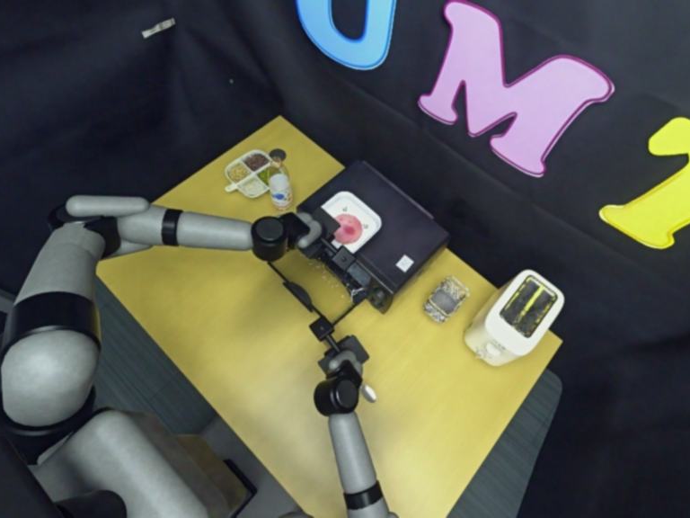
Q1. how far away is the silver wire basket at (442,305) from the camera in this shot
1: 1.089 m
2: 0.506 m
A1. 1

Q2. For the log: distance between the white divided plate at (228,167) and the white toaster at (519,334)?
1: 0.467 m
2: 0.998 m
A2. 2

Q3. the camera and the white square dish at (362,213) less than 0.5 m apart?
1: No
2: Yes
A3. 1

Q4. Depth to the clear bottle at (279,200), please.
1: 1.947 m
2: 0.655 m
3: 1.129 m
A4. 3

